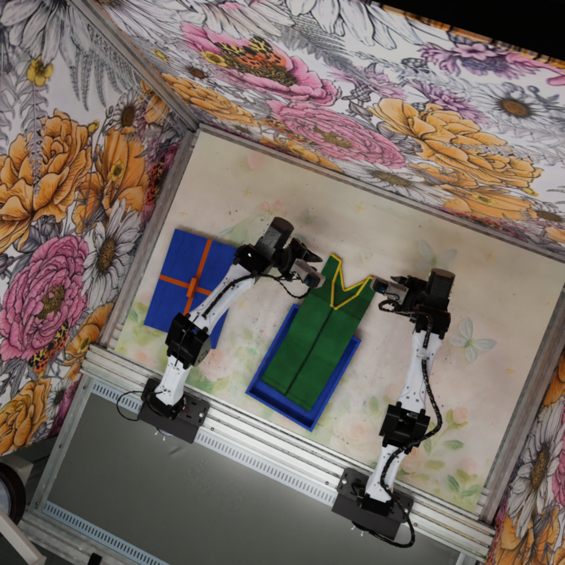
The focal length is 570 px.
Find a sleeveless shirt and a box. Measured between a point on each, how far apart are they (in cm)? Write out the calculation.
Sleeveless shirt: at (328, 326), depth: about 157.0 cm
Box: at (256, 383), depth: about 163.6 cm
Offset across the image: about 26.1 cm
Depth offset = 163.6 - 157.0 = 6.6 cm
Total distance = sqrt(offset across the image^2 + depth offset^2) = sqrt(26.1^2 + 6.6^2) = 26.9 cm
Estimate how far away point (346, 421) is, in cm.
159.2
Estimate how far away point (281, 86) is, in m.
1.141
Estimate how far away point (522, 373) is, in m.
1.526
